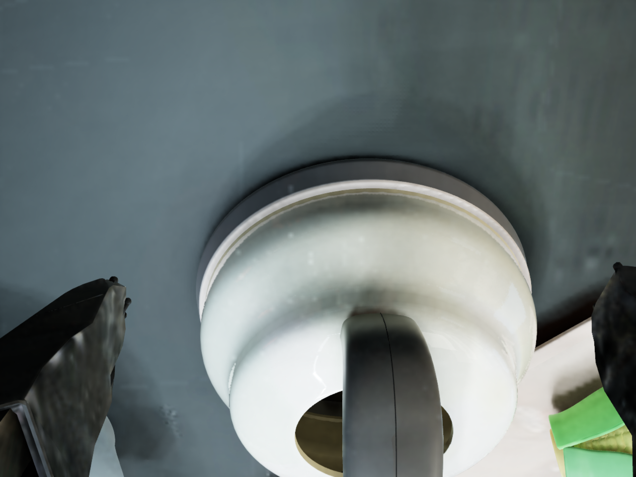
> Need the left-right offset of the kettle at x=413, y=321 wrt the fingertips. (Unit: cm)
right: 2.2 cm
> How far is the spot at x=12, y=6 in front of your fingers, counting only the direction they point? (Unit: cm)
13.8 cm
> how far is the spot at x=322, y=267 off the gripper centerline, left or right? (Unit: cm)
left: 0.4 cm
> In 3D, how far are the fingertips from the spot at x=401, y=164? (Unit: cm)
14.9 cm
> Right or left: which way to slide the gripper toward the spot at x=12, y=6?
left
